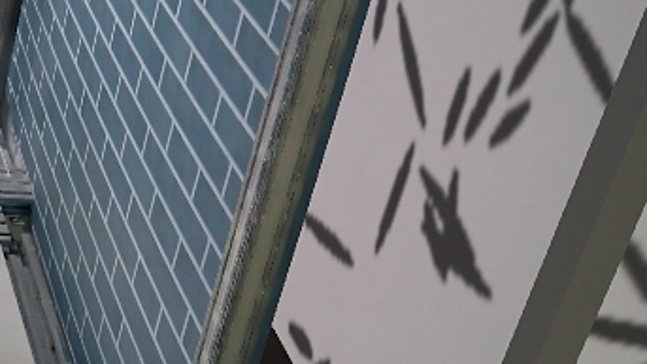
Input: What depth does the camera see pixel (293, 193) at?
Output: 1.04m
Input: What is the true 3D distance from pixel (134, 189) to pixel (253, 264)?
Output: 0.38m
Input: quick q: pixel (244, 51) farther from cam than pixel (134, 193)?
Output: no
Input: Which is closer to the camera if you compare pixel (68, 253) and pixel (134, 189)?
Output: pixel (134, 189)
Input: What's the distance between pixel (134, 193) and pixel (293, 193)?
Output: 0.40m
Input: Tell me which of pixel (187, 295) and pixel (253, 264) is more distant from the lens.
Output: pixel (187, 295)
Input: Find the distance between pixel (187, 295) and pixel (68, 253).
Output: 0.43m
